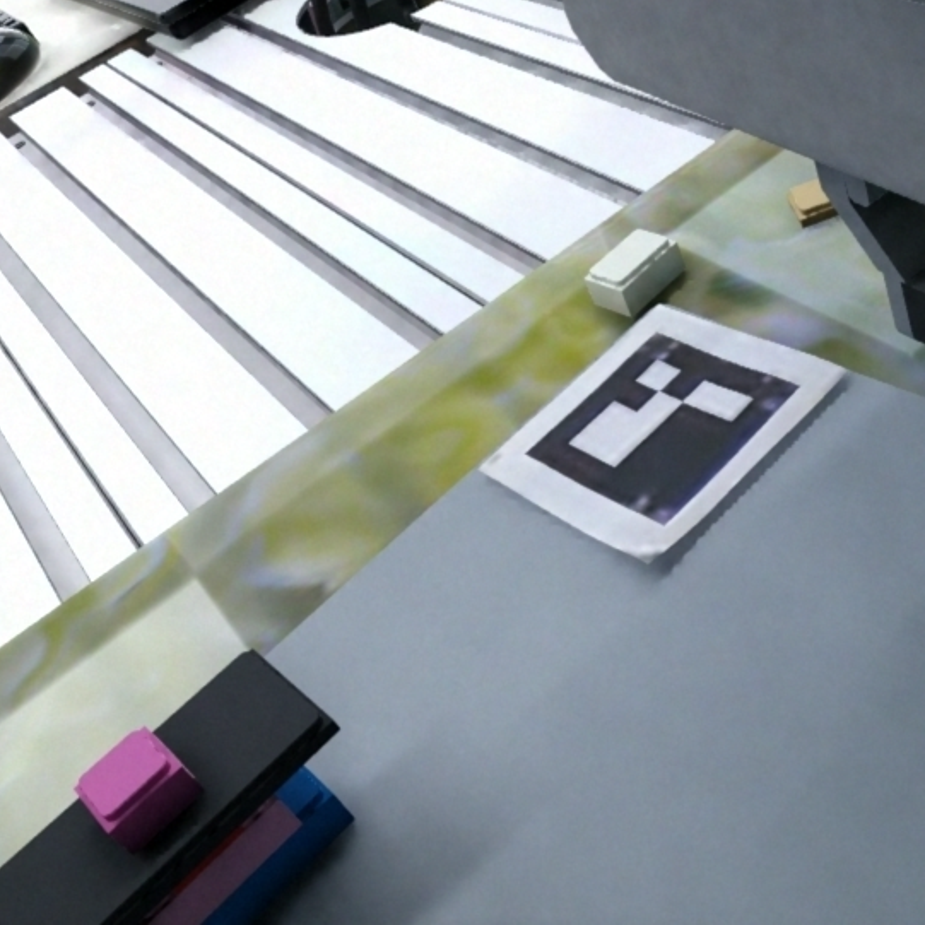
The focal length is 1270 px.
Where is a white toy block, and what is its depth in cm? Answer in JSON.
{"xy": [640, 276], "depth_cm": 35.4}
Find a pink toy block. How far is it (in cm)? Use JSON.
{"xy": [115, 790], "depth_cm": 22.3}
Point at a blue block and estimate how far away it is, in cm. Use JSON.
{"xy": [310, 795], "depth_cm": 25.1}
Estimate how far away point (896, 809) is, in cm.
22.4
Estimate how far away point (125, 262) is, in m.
0.485
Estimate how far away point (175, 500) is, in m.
0.362
